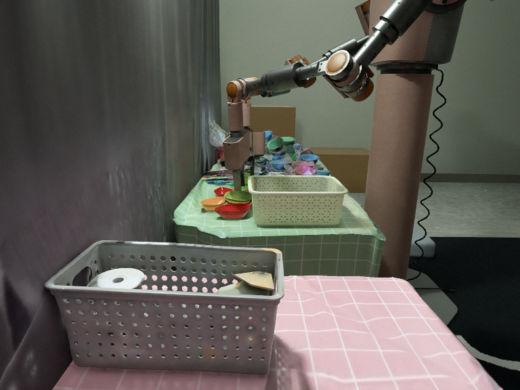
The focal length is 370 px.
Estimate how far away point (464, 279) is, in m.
1.53
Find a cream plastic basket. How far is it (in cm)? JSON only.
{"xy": [284, 210], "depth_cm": 100.2}
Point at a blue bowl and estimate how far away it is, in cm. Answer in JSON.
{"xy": [277, 166], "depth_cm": 151.9}
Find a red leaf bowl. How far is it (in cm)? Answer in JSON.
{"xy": [229, 208], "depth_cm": 110.8}
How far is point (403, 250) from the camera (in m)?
1.28
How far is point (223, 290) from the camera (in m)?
0.54
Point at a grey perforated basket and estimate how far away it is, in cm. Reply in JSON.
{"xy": [210, 353], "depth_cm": 46.9}
